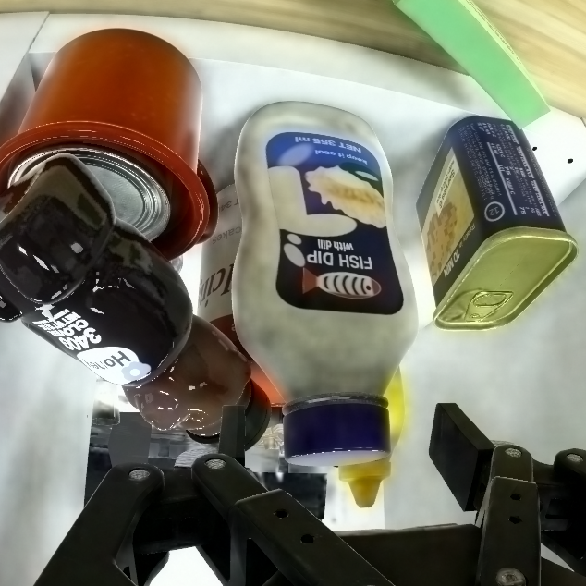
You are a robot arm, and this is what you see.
Operator: Looking from the camera, how much further away is the meat can at 480,185 than the dark brown bottle at 189,371?
A. 4.1 cm
B. 36.7 cm
C. 8.6 cm
D. 17.7 cm
Robot: A
Operator: Work out how far point 137,312 is from the camera's viewpoint.
A. 26.4 cm
B. 15.1 cm
C. 81.6 cm
D. 46.5 cm
Robot: B
Operator: How far are the dark brown bottle at 189,371 and the white sauce bottle at 311,161 from each other?
A. 4.9 cm
B. 10.7 cm
C. 2.2 cm
Robot: B
Operator: Depth estimate for the red container at 82,84, please.
A. 15.6 cm
B. 11.0 cm
Robot: A
Operator: Point 51,577 or the white sauce bottle at 311,161, farther from camera?
A. the white sauce bottle at 311,161
B. point 51,577
Robot: A
Operator: Depth check: which is nearer the camera, point 421,254 or point 345,47?
A. point 345,47
B. point 421,254
Robot: A
Operator: What is the distance between the camera and point 191,522?
A. 11.0 cm
B. 6.1 cm
Robot: A
Operator: Can you estimate how far the red container at 82,84 is from the meat can at 480,185?
A. 37.0 cm
B. 18.0 cm
Robot: B
